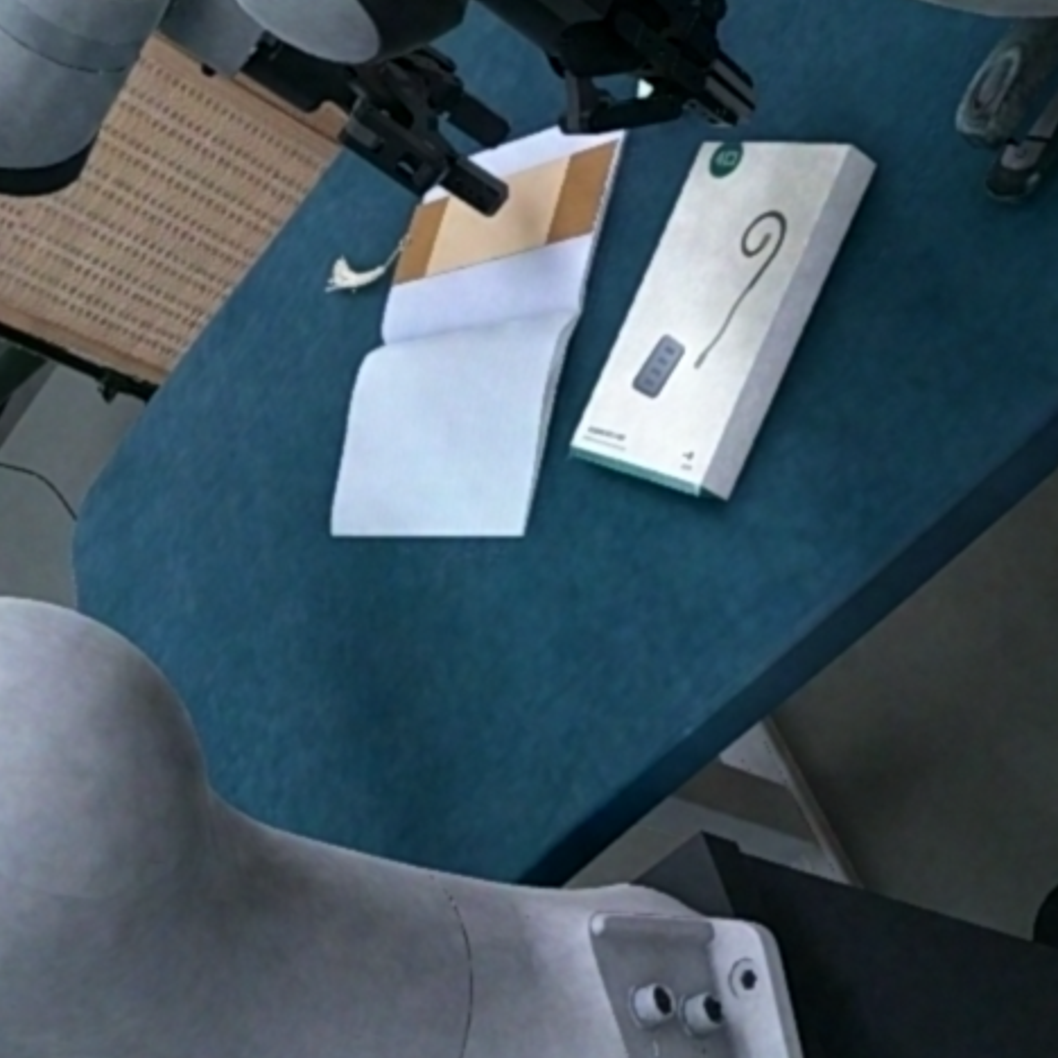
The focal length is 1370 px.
[INFO] depth at the black stapler: 59.5 cm
[INFO] physical length of the white box at 681,412: 19.2 cm
[INFO] greater camera distance (the white box at 681,412, the open white notebook): The open white notebook
